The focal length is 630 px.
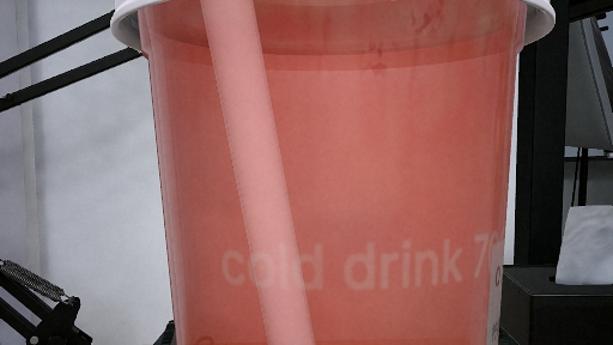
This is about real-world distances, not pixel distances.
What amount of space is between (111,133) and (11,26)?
14.4 cm

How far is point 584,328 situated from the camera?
559 mm

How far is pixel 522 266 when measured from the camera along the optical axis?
659mm

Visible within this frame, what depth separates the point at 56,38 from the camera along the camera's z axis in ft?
1.630

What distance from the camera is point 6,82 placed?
0.618m

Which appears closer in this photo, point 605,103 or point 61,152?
point 61,152

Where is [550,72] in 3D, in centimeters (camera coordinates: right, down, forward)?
(32.1, -13.2, 82.3)

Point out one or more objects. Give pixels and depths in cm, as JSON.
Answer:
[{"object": "black desk lamp", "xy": [53, 321], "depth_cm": 51.6}]

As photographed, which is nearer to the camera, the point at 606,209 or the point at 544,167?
the point at 606,209

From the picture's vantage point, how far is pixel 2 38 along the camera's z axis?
0.614 metres

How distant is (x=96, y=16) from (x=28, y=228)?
23.4 centimetres

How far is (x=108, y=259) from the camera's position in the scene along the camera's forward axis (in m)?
0.696

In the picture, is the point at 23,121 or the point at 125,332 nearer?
the point at 23,121

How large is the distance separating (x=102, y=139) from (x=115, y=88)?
58 mm

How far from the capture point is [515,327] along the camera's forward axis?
59.6 cm

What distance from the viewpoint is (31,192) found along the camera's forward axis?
0.647 meters

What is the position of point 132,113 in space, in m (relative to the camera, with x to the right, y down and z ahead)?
(-0.190, -0.065, 0.681)

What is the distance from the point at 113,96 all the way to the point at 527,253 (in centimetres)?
57.3
